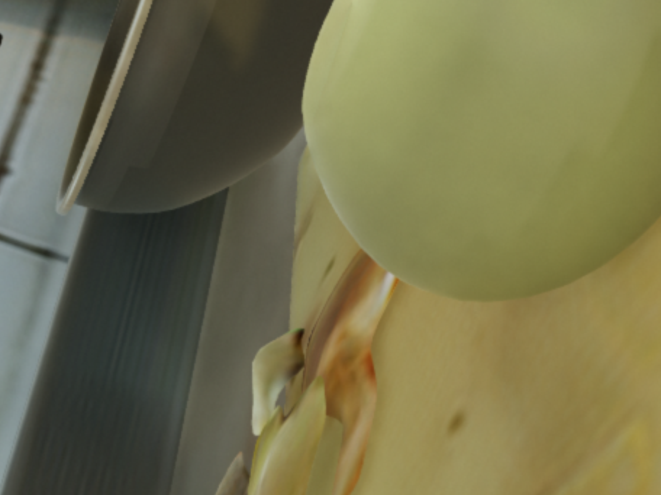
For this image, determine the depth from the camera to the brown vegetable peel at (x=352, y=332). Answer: 272 millimetres
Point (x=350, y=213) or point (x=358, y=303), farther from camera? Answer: point (x=358, y=303)
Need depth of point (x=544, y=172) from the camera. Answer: 146 millimetres
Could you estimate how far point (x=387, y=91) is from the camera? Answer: 150 millimetres
